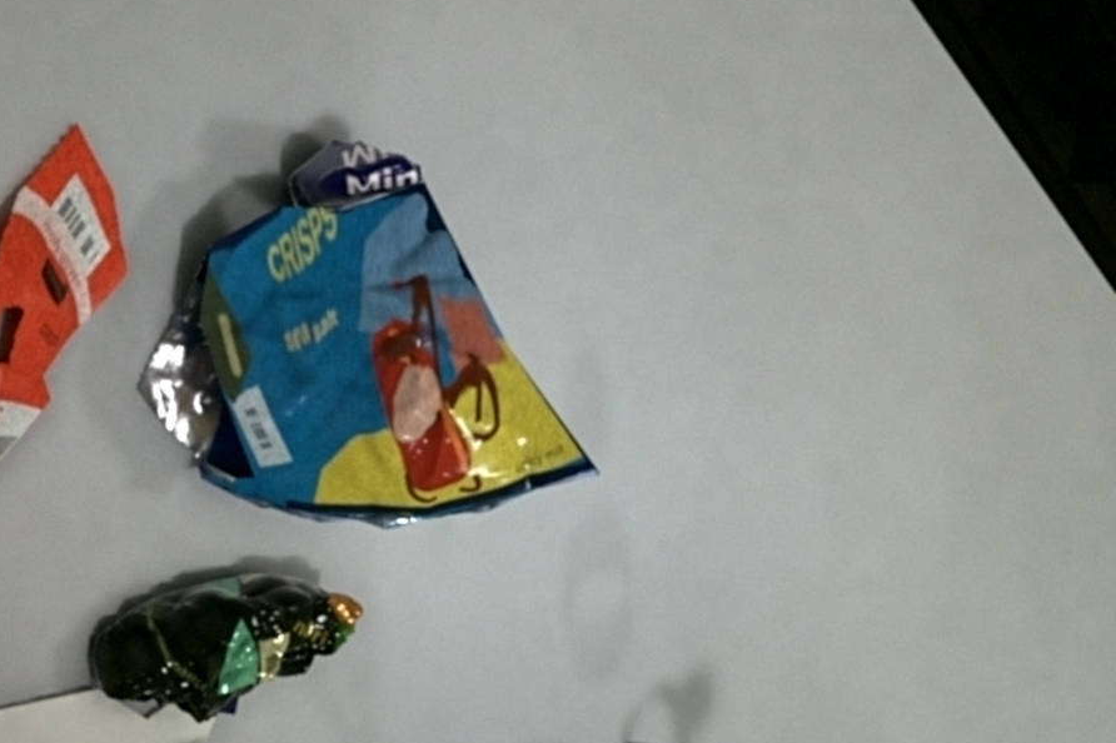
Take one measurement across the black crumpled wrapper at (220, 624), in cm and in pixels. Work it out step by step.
True size ~ 4.4 cm
Endpoints: (201, 584), (252, 690)
Size in pixels = sqrt((252 - 201)**2 + (690 - 584)**2) = 118 px
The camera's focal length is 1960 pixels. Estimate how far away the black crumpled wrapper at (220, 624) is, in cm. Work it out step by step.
Depth = focal length * true size / size in pixels = 1960 * 4.4 / 118 = 73.1 cm
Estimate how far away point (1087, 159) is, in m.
2.500
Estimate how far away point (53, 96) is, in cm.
67.5
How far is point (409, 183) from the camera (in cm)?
74.2
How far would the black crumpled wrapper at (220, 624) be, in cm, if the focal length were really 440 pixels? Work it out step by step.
Depth = focal length * true size / size in pixels = 440 * 4.4 / 118 = 16.4 cm
